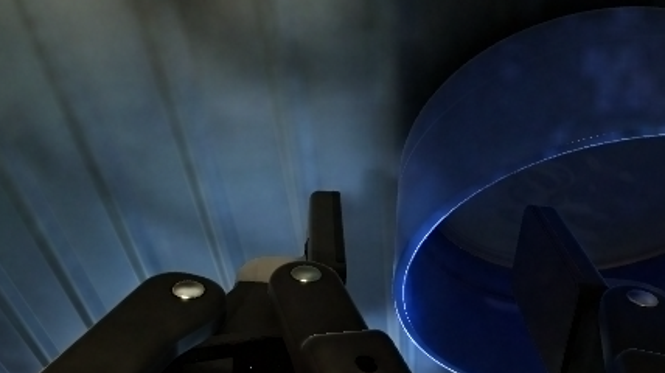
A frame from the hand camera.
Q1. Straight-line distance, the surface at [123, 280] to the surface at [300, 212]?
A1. ~0.076 meters

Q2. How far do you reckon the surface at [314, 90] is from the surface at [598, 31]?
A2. ~0.072 meters

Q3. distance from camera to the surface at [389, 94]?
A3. ~0.199 meters

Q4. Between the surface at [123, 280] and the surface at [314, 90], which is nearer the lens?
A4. the surface at [314, 90]

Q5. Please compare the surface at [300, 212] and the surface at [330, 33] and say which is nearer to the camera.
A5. the surface at [330, 33]

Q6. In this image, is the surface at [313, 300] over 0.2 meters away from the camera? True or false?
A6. false

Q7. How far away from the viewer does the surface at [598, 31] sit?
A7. ~0.164 meters

